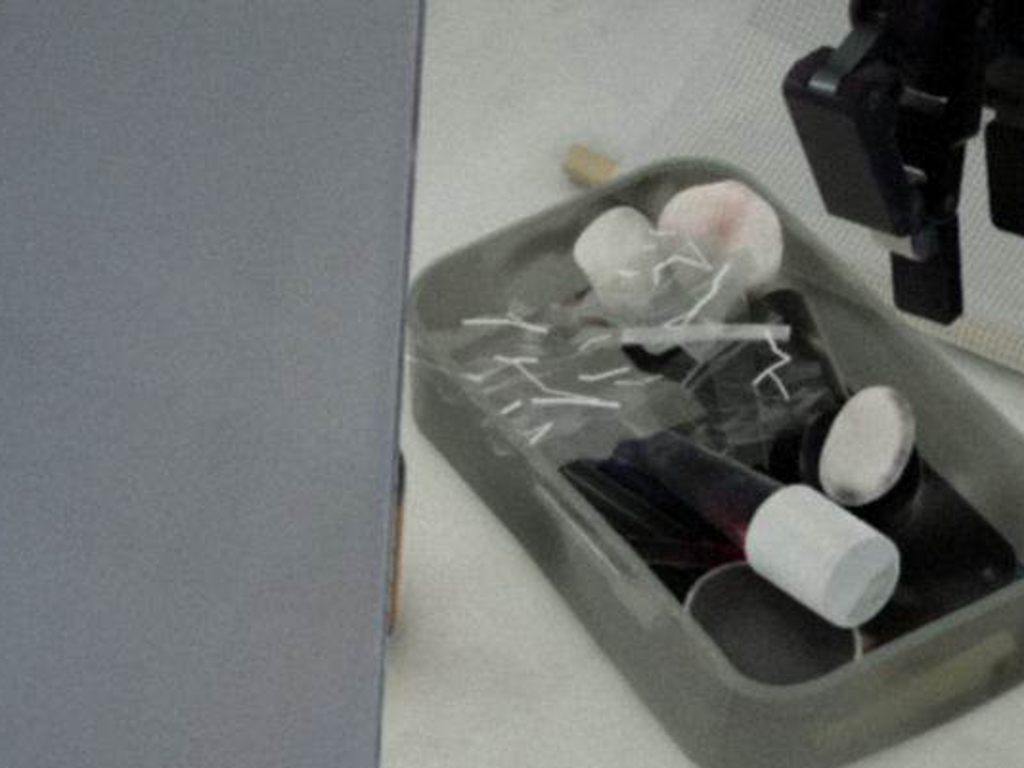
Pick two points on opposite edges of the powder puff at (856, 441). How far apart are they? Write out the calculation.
Actual size ≈ 2.7 cm
Edge pixels: (830, 428), (905, 465)
Apparent size = √((905 - 830)² + (465 - 428)²) = 84 px
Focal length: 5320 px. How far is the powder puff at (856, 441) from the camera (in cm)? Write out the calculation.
Depth = focal length · actual size / apparent size = 5320 · 2.7 / 84 = 171.0 cm
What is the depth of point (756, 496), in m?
1.66
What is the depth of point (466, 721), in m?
1.67
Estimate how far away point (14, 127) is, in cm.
64.5
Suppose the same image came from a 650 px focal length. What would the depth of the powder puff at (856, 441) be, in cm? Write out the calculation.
Depth = focal length · actual size / apparent size = 650 · 2.7 / 84 = 20.9 cm
